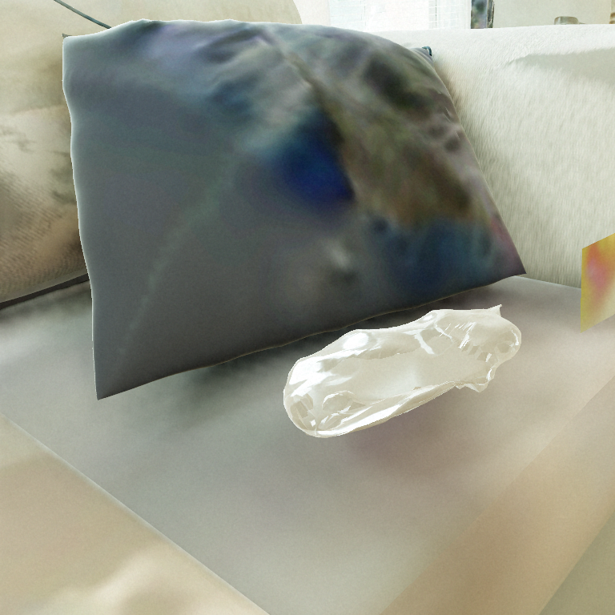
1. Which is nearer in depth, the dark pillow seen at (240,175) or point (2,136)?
The dark pillow seen at (240,175).
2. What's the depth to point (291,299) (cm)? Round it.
~57 cm.
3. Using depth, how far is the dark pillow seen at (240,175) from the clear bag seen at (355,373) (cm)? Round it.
~21 cm.
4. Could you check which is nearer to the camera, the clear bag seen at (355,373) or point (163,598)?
Point (163,598).
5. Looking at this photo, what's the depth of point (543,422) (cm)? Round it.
~52 cm.
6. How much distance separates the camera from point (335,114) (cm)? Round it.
~68 cm.
